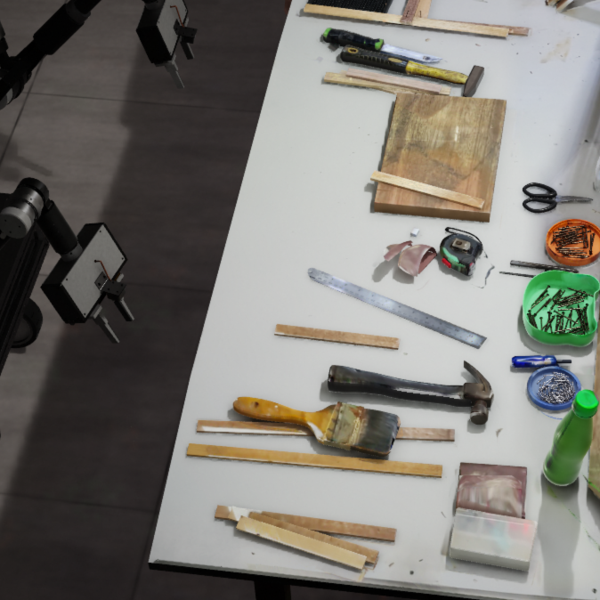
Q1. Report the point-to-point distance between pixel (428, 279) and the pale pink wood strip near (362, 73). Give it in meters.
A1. 0.51

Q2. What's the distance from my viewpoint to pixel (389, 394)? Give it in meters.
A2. 2.65

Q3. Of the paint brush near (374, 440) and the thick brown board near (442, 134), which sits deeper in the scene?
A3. thick brown board

